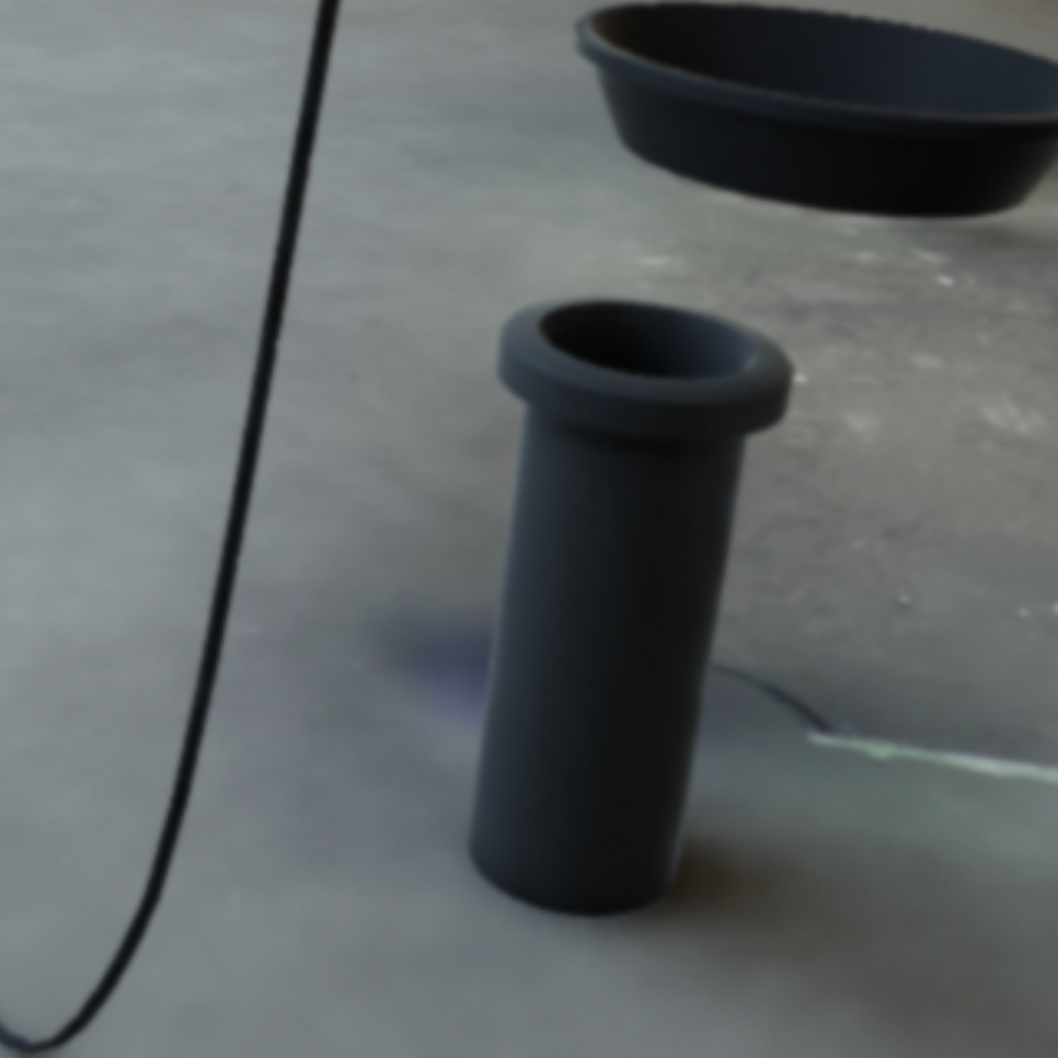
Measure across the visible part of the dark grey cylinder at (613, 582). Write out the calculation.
Real size ≈ 27.3 cm
Edge pixels: (566, 912), (654, 299)
Size in the image = √((654 − 566)² + (912 − 299)²) = 619 px
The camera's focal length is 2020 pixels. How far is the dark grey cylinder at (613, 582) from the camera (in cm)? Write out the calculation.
Depth = focal length × real size ÷ size in the image = 2020 × 27.3 ÷ 619 = 89.1 cm
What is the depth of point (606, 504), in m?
0.83
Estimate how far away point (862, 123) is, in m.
1.89
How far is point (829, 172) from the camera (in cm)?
195.0
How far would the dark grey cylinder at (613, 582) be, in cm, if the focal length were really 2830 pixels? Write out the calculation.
Depth = focal length × real size ÷ size in the image = 2830 × 27.3 ÷ 619 = 124.8 cm
